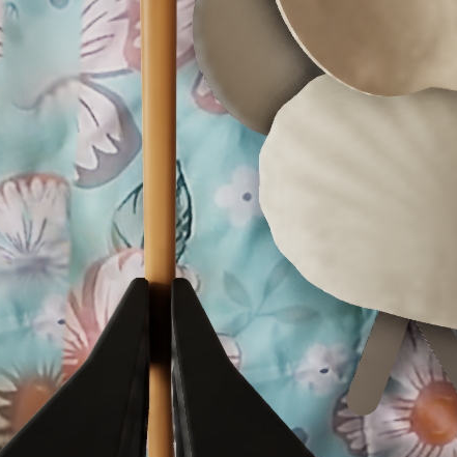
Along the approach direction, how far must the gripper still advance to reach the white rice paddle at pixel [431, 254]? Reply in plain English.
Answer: Roughly 4.6 cm ahead of the tips.
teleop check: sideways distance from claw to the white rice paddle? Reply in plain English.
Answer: For the white rice paddle: 7.6 cm right.
